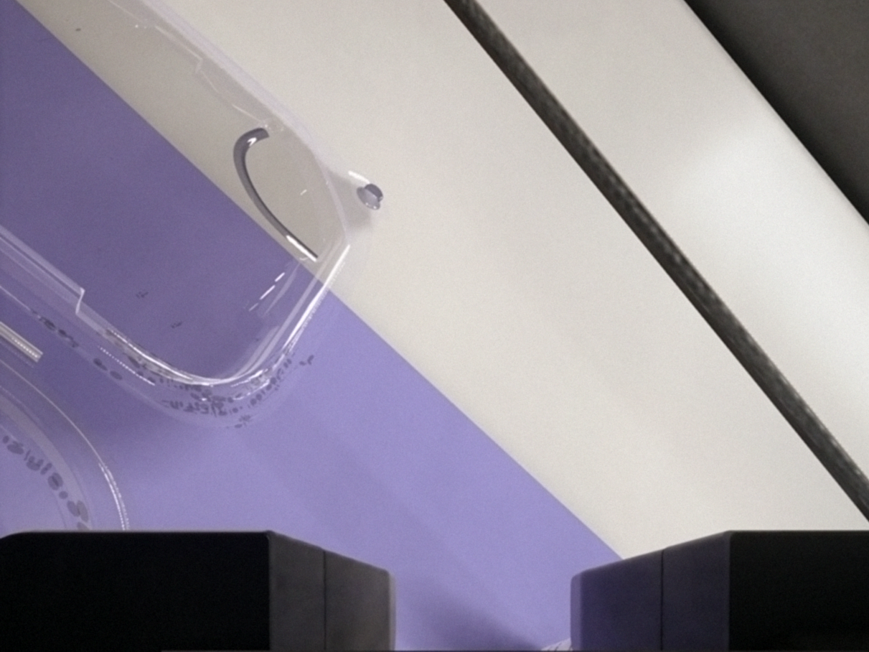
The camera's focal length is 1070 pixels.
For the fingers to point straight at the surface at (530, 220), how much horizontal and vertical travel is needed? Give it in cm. right by 2.4; up by 6.9
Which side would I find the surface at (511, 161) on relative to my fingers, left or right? right
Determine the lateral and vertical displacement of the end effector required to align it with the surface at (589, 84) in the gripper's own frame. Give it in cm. right by 5.5; up by 13.3
